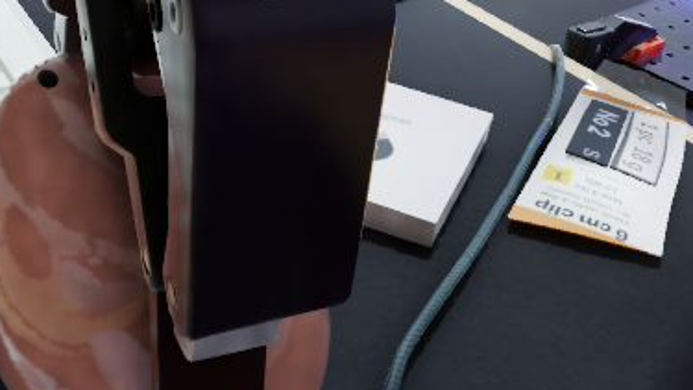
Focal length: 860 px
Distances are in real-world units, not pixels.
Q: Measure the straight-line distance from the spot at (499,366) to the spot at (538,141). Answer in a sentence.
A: The vector from the spot at (499,366) to the spot at (538,141) has a length of 0.138 m.
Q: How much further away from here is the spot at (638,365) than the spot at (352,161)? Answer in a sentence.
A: Subtracting the depth of the spot at (352,161) from that of the spot at (638,365) gives 0.163 m.
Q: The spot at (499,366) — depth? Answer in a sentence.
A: From where the picture was taken, the spot at (499,366) is about 0.279 m away.
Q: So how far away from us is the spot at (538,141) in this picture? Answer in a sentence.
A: The camera is separated from the spot at (538,141) by 0.384 m.
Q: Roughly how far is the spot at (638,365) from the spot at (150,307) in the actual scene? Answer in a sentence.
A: The distance of the spot at (638,365) from the spot at (150,307) is about 0.184 m.
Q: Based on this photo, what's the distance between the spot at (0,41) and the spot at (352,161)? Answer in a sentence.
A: Going straight from the spot at (0,41) to the spot at (352,161) covers 0.278 m.
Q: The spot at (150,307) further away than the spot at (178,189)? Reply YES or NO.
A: YES
